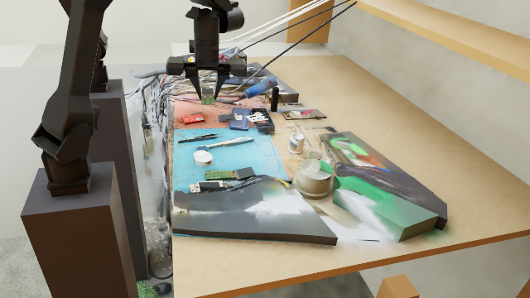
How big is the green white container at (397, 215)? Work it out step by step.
Actual size ≈ 17.5 cm
Edge pixels: (333, 189), (426, 232)
Size in pixels = sqrt((426 - 333)^2 + (232 - 189)^2) = 102 px
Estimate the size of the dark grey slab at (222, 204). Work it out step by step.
Actual size ≈ 25.2 cm
Edge pixels: (171, 201), (315, 211)
Size in pixels = sqrt((315 - 171)^2 + (211 - 201)^2) = 144 px
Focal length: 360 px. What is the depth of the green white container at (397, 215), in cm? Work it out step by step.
Depth = focal length * actual size / size in pixels = 360 * 17.5 / 102 = 61.8 cm
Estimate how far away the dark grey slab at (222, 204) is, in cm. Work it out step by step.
Depth = focal length * actual size / size in pixels = 360 * 25.2 / 144 = 63.0 cm
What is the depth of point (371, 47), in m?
1.309
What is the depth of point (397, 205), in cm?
63.9
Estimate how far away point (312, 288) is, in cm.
145.8
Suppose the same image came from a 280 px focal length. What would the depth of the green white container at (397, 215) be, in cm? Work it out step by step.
Depth = focal length * actual size / size in pixels = 280 * 17.5 / 102 = 48.0 cm
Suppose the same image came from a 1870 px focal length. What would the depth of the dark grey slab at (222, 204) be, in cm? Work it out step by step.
Depth = focal length * actual size / size in pixels = 1870 * 25.2 / 144 = 327.2 cm
